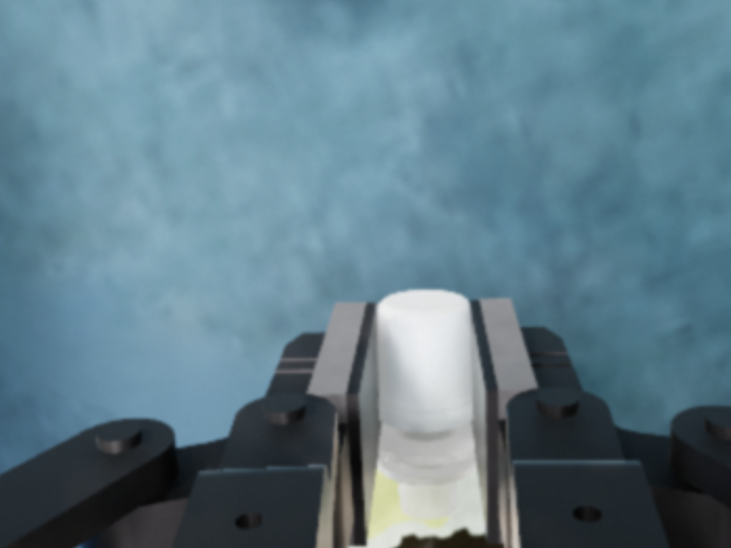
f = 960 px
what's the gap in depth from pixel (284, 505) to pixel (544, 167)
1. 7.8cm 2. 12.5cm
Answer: 2
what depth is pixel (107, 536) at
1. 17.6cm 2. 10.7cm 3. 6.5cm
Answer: 2
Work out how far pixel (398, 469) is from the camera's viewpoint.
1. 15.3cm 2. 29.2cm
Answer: 1
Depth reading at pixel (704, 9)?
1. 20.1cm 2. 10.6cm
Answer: 1
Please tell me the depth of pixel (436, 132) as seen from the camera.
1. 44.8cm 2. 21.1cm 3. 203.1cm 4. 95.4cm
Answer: 2
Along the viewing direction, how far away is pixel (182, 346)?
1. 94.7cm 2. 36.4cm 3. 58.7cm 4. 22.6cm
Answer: 4
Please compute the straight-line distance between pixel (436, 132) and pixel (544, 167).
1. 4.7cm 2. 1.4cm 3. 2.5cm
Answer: 3
